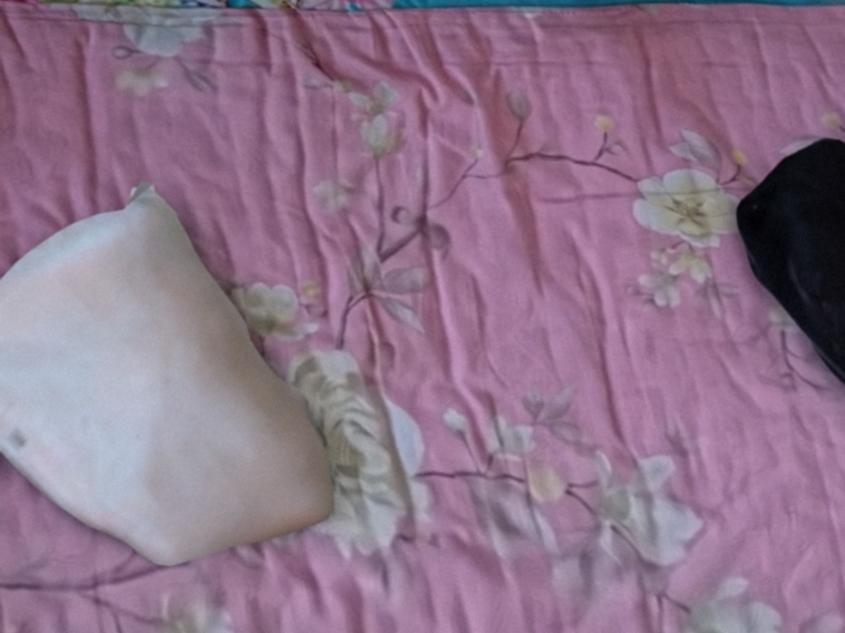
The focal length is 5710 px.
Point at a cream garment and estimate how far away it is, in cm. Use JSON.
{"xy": [128, 409], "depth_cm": 411.9}
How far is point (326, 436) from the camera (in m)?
4.229
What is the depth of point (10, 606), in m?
4.059
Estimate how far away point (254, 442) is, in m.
4.151
